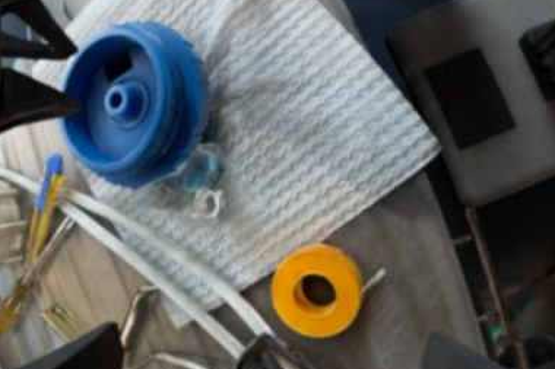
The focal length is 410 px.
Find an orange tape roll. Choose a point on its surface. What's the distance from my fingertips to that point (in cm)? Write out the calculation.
Where the fingertips would meet: pixel (274, 347), depth ≈ 11.1 cm
Orange tape roll: pixel (316, 325), depth ≈ 23.1 cm
Forward = object depth - fingertip depth = 23.1 - 11.1 = 12.0 cm
Right of the fingertips ≈ 3.0 cm
Down from the fingertips ≈ 2.7 cm
Distance = √(forward² + right² + down²) = √(12.0² + 3.0² + 2.7²) = 12.7 cm
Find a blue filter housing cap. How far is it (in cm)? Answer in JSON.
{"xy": [129, 104], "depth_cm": 23.4}
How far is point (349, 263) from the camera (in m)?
0.225
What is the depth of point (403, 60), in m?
0.863
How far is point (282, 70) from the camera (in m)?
0.235
